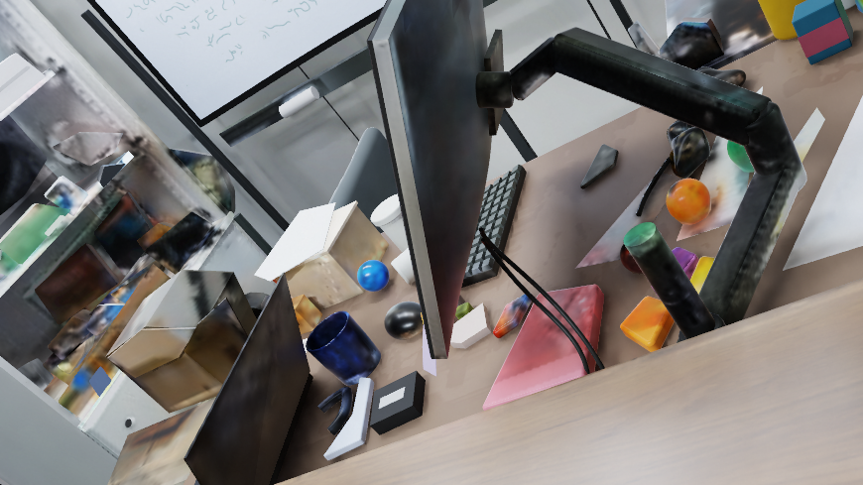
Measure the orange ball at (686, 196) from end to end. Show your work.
True size ≈ 6.1 cm
Edges: (678, 180), (699, 222)
Size in pixels = √((699 − 678)² + (222 − 180)²) = 47 px
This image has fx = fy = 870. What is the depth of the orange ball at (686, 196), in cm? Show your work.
Depth = focal length × true size / size in pixels = 870 × 6.1 / 47 = 112.9 cm
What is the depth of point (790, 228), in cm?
103.4
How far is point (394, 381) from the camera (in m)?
1.247
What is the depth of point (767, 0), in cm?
132.6
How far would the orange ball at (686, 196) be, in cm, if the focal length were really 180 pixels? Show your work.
Depth = focal length × true size / size in pixels = 180 × 6.1 / 47 = 23.4 cm
